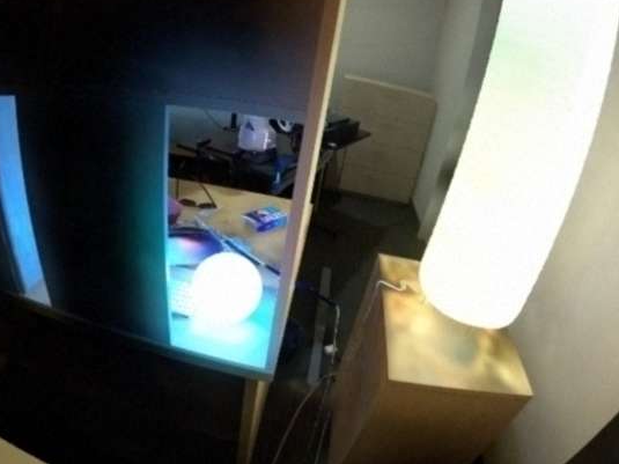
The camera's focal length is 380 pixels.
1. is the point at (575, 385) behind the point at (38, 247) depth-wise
Yes
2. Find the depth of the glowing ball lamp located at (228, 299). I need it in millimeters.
686 mm
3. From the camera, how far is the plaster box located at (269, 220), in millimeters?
1144 mm
